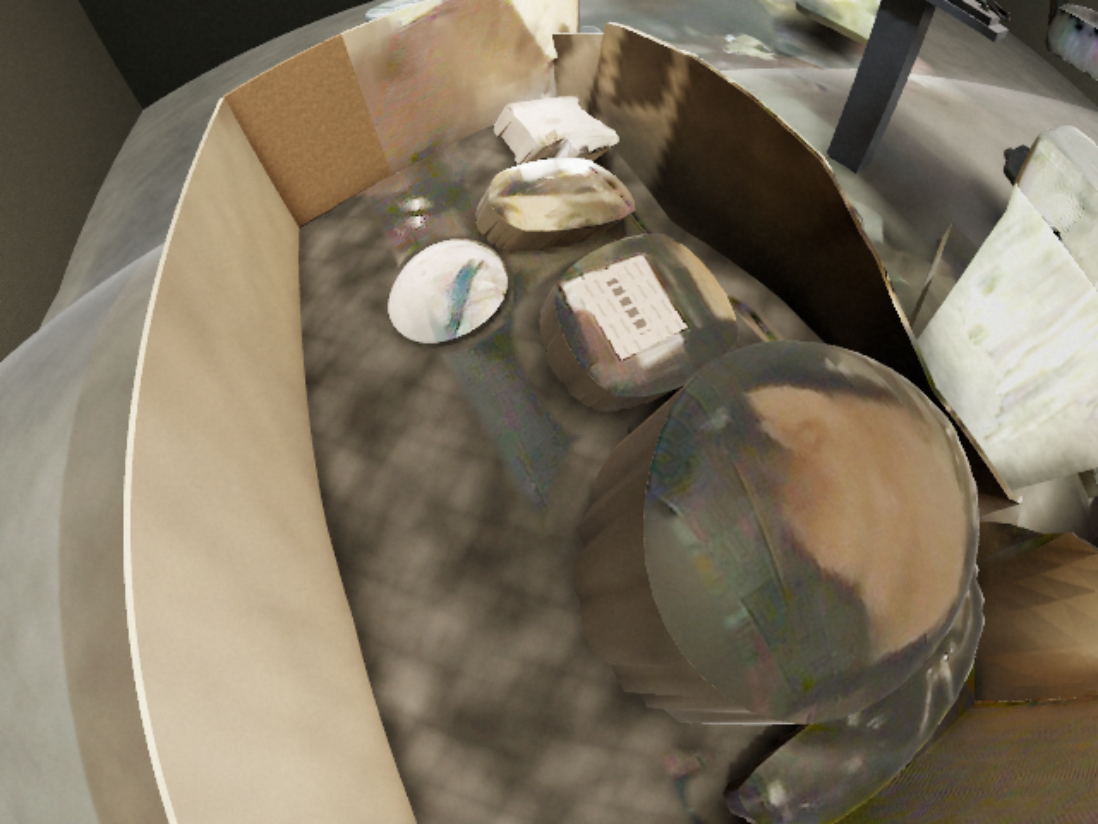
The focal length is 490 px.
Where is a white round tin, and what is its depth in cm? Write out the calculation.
Position in the image: (474, 277)
Endpoints: (389, 319), (502, 262)
Size in the image = √((502 - 389)² + (319 - 262)²) = 127 px
Physical size ≈ 9.5 cm
Depth = focal length · physical size / size in the image = 490 · 9.5 / 127 = 36.7 cm
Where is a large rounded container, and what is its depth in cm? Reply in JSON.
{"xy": [786, 551], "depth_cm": 18.4}
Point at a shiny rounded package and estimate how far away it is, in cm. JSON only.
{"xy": [560, 193], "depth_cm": 34.1}
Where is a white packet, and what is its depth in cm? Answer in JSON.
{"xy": [542, 119], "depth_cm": 38.8}
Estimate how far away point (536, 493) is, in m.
0.295
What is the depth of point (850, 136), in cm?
49.9
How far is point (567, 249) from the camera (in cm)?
37.3
